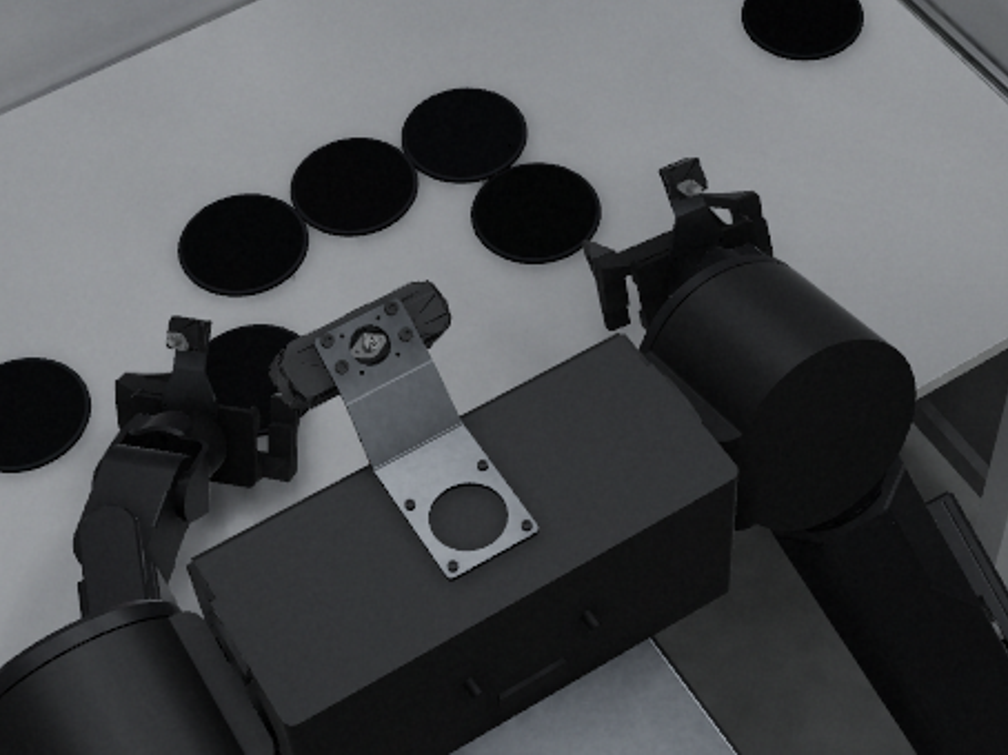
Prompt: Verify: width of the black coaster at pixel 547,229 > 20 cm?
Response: No

